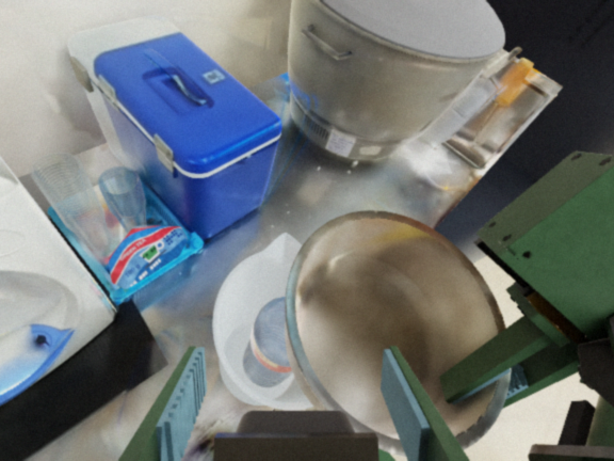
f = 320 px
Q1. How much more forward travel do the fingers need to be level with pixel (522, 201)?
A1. Approx. 5.8 centimeters.

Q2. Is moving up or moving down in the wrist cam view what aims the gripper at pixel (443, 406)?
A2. Down.

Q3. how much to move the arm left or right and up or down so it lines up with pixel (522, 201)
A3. 14.0 centimeters right, 7.4 centimeters up.

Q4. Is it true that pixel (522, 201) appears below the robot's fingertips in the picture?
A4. No.

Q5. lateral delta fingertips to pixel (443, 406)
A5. 11.2 centimeters right.

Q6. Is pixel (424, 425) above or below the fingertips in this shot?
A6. Below.

